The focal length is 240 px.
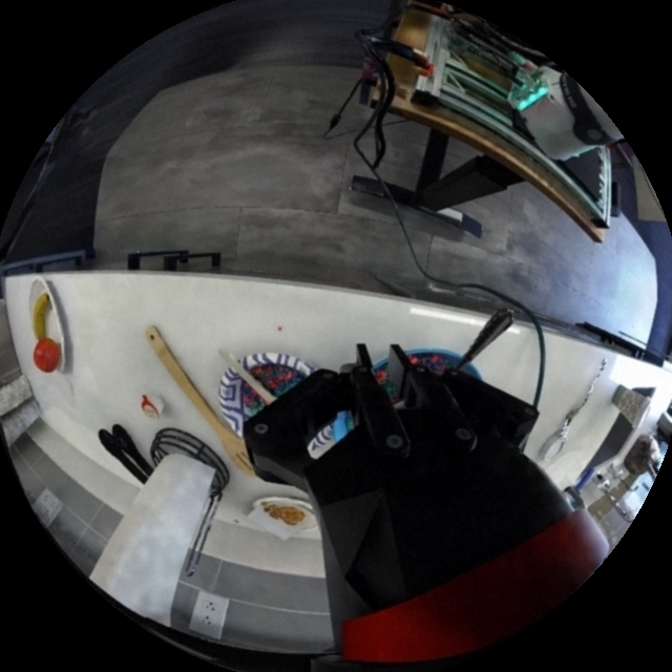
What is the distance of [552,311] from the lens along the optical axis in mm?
1127

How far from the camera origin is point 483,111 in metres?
0.212

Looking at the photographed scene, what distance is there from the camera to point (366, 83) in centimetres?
25.9

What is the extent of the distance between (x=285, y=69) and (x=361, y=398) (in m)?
1.605

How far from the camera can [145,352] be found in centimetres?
28.6

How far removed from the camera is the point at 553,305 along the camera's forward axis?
1113 millimetres

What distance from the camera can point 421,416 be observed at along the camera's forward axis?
0.092 m

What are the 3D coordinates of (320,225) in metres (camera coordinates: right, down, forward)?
(-0.069, -0.504, 1.018)

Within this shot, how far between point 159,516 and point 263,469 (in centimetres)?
30.5

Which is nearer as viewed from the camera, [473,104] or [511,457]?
[511,457]

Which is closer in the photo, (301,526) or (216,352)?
(216,352)

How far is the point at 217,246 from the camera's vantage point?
3.417ft

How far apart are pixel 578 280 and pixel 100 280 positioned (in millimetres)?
2243

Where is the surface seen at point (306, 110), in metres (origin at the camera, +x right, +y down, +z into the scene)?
(-0.147, -1.106, 0.813)

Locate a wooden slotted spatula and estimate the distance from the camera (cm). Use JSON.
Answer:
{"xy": [240, 455], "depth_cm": 33.6}

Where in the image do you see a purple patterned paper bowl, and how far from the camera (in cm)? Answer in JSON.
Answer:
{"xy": [237, 411], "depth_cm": 28.6}

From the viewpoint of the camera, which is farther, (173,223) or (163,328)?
(173,223)

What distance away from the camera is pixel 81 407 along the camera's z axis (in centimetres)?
34.1

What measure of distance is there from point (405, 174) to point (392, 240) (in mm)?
344

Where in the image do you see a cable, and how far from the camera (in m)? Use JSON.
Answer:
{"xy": [541, 352], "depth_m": 0.250}
